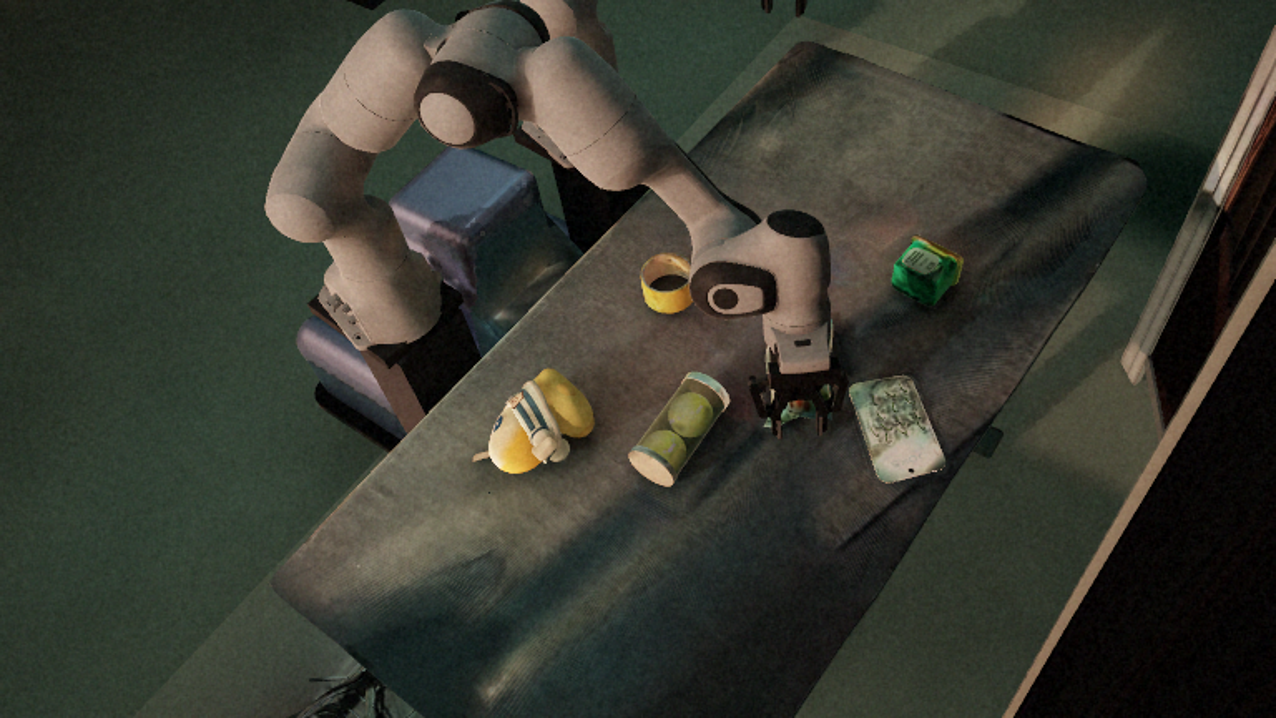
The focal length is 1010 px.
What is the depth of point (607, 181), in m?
1.196
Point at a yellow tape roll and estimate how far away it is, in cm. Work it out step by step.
Location: (655, 268)
Opposite edges: (665, 252), (667, 312)
Apparent size = sqrt((667 - 665)^2 + (312 - 252)^2) = 60 px
Physical size: about 9.9 cm
Depth = focal length * physical size / apparent size = 1010 * 9.9 / 60 = 166.7 cm
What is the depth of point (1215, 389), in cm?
58.0
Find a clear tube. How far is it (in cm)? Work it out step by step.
Location: (696, 414)
Opposite edges: (665, 405), (705, 434)
Apparent size = sqrt((705 - 665)^2 + (434 - 405)^2) = 49 px
Physical size: about 7.0 cm
Depth = focal length * physical size / apparent size = 1010 * 7.0 / 49 = 144.3 cm
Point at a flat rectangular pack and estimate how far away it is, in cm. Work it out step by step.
Location: (898, 411)
Opposite edges: (864, 438), (927, 416)
Apparent size = sqrt((927 - 864)^2 + (438 - 416)^2) = 67 px
Physical size: about 9.7 cm
Depth = focal length * physical size / apparent size = 1010 * 9.7 / 67 = 146.2 cm
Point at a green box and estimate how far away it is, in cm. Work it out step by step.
Location: (936, 276)
Opposite edges: (898, 259), (948, 287)
Apparent size = sqrt((948 - 898)^2 + (287 - 259)^2) = 57 px
Physical size: about 8.9 cm
Depth = focal length * physical size / apparent size = 1010 * 8.9 / 57 = 157.7 cm
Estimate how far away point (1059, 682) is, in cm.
89.8
